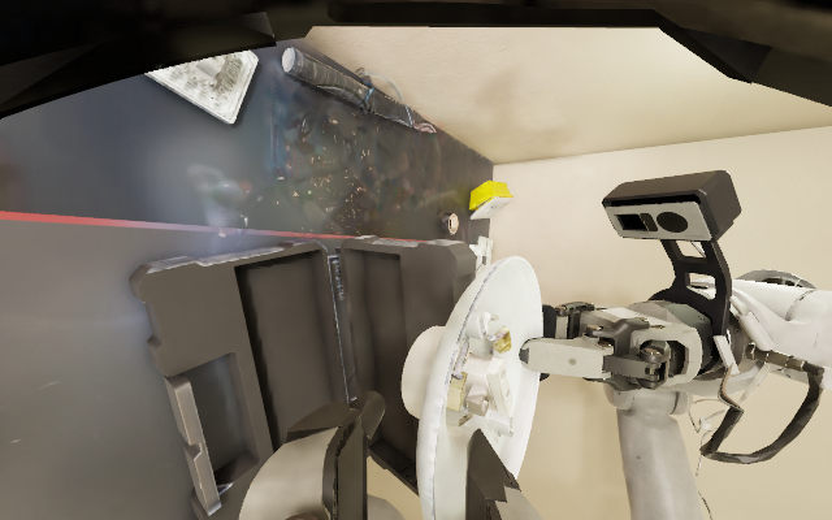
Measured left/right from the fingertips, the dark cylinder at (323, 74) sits eleven centimetres to the left.
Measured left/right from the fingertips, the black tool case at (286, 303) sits sixteen centimetres to the left.
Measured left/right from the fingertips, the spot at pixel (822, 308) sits thirty centimetres to the right.
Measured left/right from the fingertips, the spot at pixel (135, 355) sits twenty-four centimetres to the left.
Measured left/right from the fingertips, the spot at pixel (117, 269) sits twenty-four centimetres to the left.
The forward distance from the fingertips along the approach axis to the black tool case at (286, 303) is twenty-four centimetres.
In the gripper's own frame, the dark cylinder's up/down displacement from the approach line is twenty-six centimetres up.
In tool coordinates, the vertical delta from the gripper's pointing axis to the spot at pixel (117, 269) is five centimetres up.
